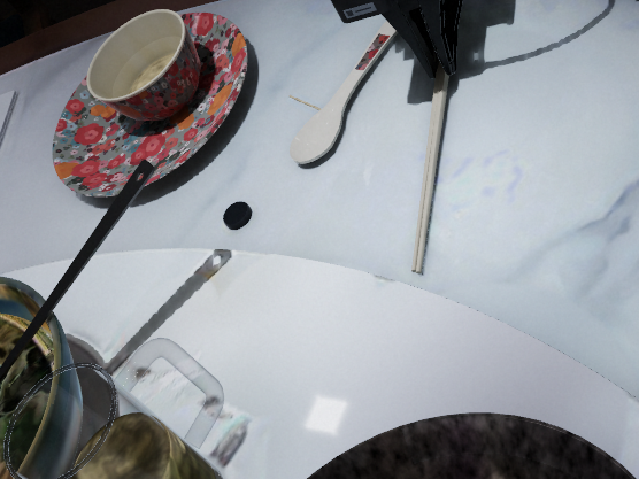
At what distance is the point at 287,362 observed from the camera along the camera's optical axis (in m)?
0.86

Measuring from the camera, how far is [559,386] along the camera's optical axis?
744 mm

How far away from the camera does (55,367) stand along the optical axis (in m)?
0.85

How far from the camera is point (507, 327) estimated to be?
2.581ft

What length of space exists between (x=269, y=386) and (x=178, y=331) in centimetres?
10.9

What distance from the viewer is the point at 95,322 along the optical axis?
3.228 feet

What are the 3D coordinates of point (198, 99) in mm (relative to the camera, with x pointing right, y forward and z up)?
(-110, 1130, 127)

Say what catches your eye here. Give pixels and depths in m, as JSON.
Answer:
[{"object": "beige chopsticks", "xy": [445, 86], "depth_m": 0.975}, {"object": "glass mug", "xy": [89, 472], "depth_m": 0.719}, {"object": "red floral bowl", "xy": [145, 47], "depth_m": 1.166}, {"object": "white spoon", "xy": [309, 146], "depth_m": 1.022}]

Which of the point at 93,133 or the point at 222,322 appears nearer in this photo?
the point at 222,322

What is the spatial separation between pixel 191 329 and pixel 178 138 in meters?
0.24

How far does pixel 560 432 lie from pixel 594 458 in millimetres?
22

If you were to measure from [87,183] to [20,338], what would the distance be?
0.23 metres

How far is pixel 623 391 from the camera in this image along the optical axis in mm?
721

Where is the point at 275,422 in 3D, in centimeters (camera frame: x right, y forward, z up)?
(-3.0, 83.6, -12.3)

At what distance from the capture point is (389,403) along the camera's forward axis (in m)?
0.80

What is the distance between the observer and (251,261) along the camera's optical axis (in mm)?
937

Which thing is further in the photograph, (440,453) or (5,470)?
(5,470)

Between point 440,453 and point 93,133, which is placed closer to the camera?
point 440,453
